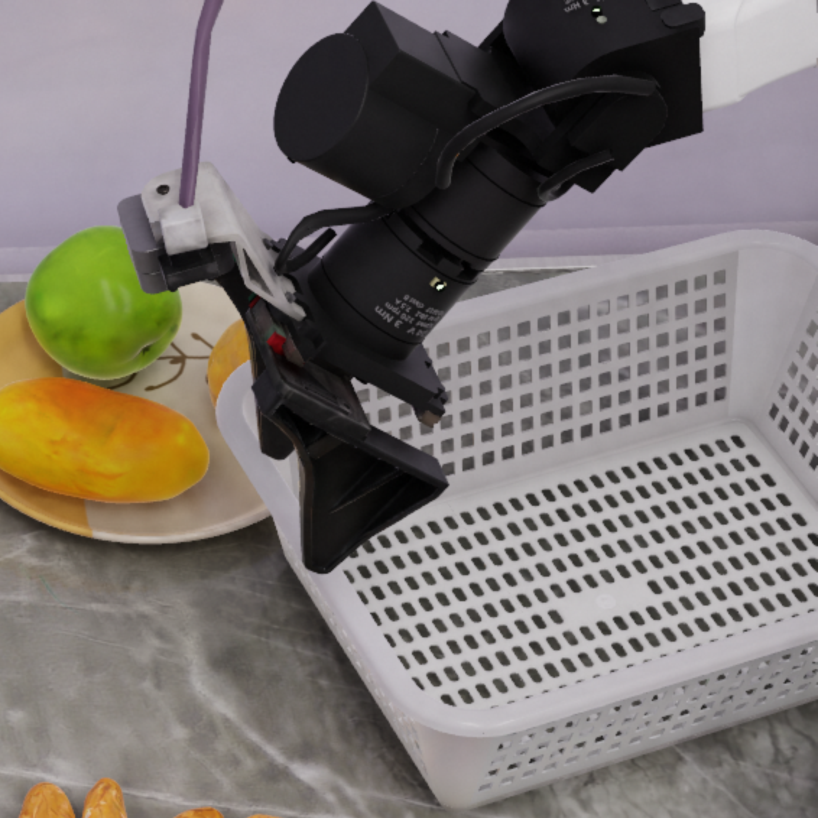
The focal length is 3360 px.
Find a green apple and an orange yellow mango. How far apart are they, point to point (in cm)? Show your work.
Green apple: pixel (97, 296), depth: about 174.3 cm
Orange yellow mango: pixel (106, 425), depth: about 169.7 cm
Difference in the image plane: about 6.7 cm
Depth difference = 174.3 - 169.7 = 4.6 cm
Straight-line distance = sqrt(difference in the image plane^2 + depth difference^2) = sqrt(6.7^2 + 4.6^2) = 8.1 cm
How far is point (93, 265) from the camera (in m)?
1.747
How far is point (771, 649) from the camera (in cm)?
154.0
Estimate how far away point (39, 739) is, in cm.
161.4
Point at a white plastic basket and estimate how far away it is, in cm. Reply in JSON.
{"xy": [768, 334], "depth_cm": 177.4}
